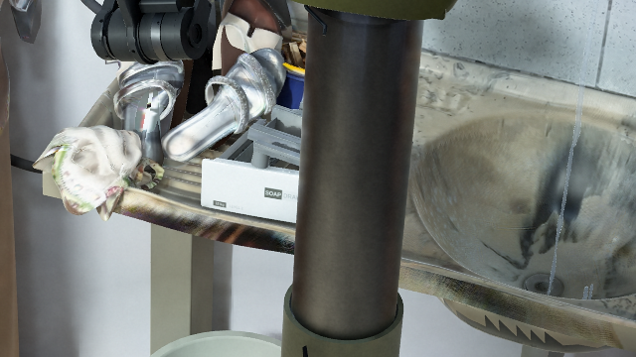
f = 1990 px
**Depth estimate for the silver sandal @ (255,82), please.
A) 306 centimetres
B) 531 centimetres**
A

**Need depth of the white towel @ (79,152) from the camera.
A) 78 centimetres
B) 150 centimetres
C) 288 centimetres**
C

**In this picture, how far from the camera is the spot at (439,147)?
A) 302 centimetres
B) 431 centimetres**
A

